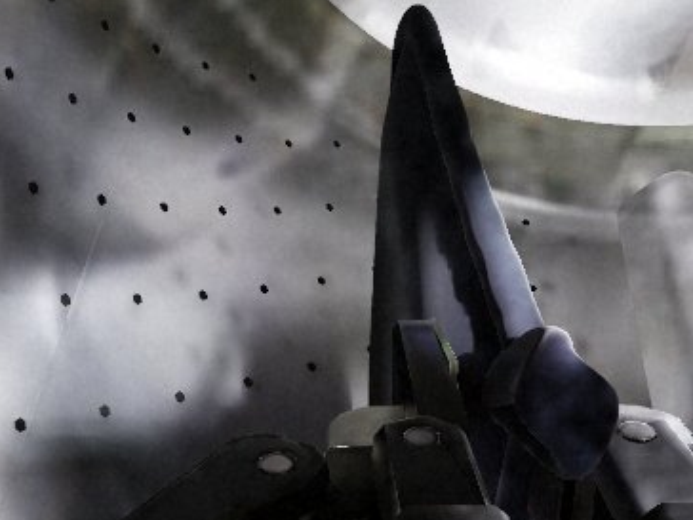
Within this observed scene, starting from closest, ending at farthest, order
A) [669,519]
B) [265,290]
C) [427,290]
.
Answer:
[669,519]
[427,290]
[265,290]

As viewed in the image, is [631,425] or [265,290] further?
[265,290]

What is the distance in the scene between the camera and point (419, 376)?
0.148 meters

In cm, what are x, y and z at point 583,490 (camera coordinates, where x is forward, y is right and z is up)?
(13.3, 3.1, -3.0)

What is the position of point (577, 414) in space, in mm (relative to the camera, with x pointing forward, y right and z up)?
(117, 26, -18)

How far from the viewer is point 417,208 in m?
0.197

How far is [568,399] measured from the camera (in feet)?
0.388

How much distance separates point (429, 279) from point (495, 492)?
38mm

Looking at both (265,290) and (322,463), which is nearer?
(322,463)

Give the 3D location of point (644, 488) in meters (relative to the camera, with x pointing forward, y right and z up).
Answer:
(0.115, 0.033, -0.025)

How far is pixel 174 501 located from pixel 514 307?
0.193ft

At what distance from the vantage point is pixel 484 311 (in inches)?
6.21

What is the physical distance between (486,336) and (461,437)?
0.105 ft

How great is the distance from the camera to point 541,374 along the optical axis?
122 mm

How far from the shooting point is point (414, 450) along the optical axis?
0.403 ft

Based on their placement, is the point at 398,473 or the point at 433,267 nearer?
the point at 398,473

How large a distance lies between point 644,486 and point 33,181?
0.241m

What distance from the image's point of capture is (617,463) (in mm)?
120

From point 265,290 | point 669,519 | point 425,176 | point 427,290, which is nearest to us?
point 669,519

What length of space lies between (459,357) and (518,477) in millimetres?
20

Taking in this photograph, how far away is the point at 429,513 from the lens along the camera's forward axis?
103 mm

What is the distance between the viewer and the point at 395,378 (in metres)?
0.166
